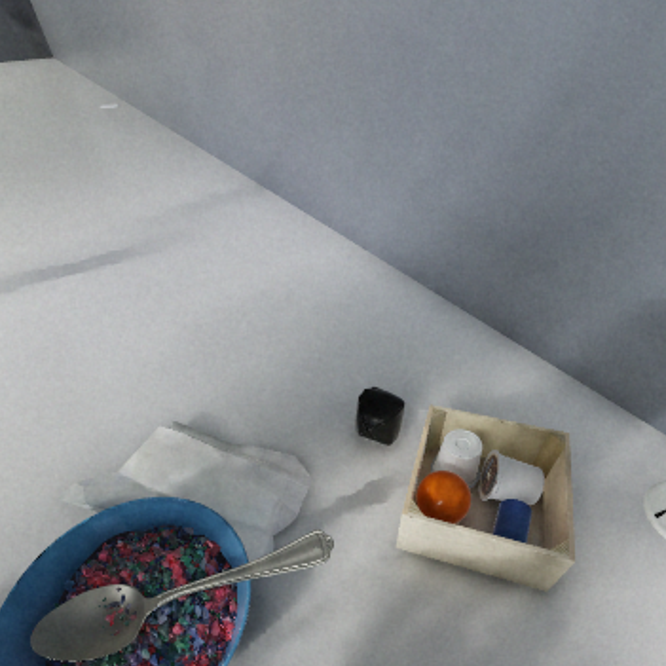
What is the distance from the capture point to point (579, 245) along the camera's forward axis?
47.7 cm

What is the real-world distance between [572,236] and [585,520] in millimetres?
303

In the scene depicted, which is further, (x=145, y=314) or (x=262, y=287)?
(x=262, y=287)

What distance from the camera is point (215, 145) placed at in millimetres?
1299

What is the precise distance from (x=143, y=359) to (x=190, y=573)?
1.195ft

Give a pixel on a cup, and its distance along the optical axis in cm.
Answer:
[513,477], 35.1 cm

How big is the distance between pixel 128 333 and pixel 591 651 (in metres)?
0.675

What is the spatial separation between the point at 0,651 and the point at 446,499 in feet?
1.123

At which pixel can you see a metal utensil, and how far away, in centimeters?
(55, 629), 25.5 centimeters

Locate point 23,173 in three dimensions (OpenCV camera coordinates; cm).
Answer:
(-83.8, -38.5, 128.2)

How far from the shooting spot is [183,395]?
0.526m

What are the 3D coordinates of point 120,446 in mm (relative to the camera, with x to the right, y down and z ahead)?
(-243, 140, 459)

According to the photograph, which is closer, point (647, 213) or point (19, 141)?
point (647, 213)

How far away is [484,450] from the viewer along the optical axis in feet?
1.354

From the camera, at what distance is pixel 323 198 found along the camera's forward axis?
35.52 inches

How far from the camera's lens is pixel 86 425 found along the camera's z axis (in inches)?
19.26

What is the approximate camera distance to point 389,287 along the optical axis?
720mm

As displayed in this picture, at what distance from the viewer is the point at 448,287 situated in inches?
26.35

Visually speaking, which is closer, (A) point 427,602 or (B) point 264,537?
(A) point 427,602
